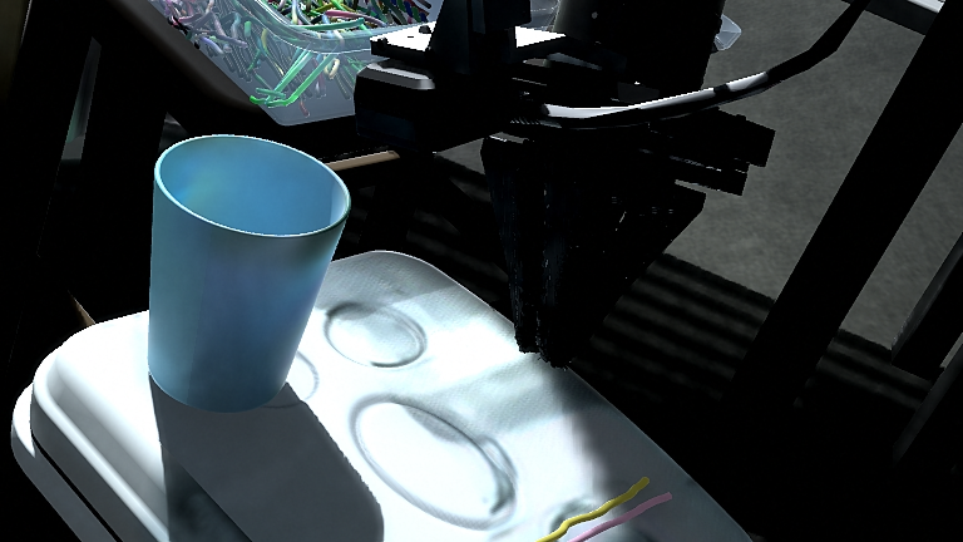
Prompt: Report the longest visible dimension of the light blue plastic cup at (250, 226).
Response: About 0.107m.

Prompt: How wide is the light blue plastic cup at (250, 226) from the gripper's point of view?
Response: About 0.065m.

